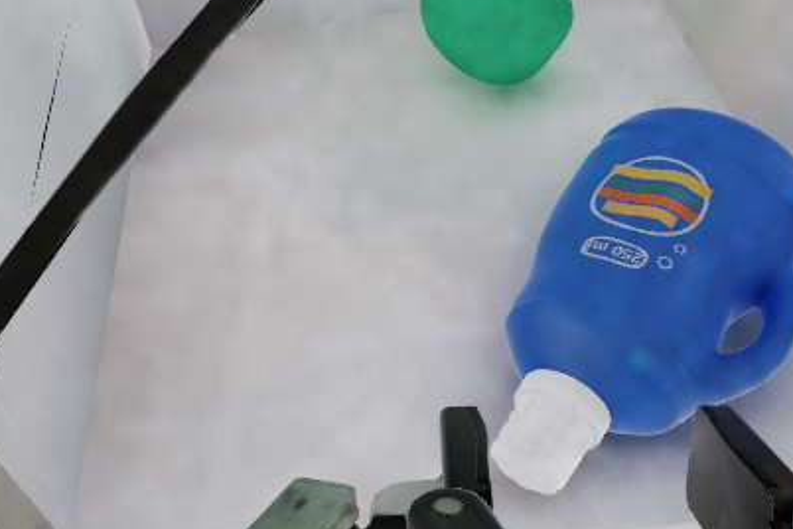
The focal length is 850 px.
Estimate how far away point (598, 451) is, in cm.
23.7
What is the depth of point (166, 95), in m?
0.106
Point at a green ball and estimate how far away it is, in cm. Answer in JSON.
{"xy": [486, 0], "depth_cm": 30.8}
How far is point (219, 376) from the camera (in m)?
0.268
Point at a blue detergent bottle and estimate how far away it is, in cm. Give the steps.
Pixel: (707, 190)
Edges: (532, 262), (780, 365)
Apparent size = sqrt((780 - 532)**2 + (365 - 262)**2) = 269 px
Real size ~ 7.0 cm
Depth = focal length * real size / apparent size = 850 * 7.0 / 269 = 22.1 cm
